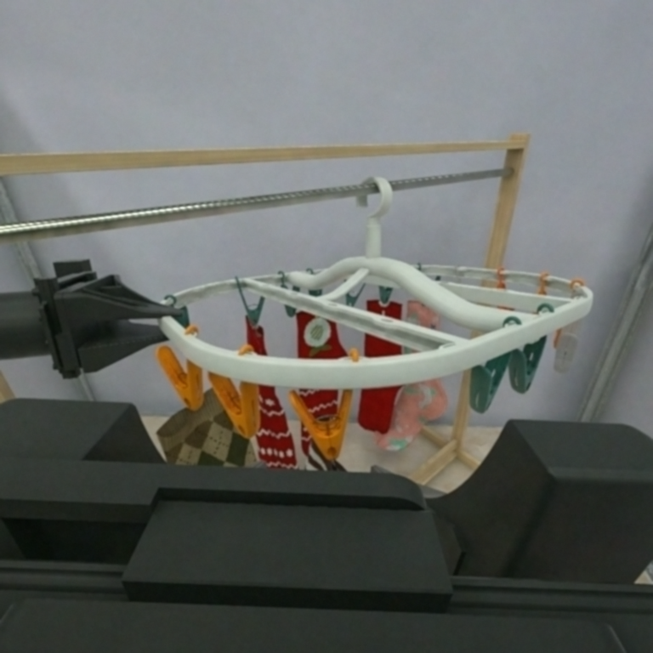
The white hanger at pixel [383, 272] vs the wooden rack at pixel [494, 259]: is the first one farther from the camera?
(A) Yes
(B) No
(B) No
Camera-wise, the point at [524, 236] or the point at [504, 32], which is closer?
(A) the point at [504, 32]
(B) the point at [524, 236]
(A) the point at [504, 32]
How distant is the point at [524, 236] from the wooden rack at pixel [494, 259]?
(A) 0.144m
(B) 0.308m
(A) 0.144m
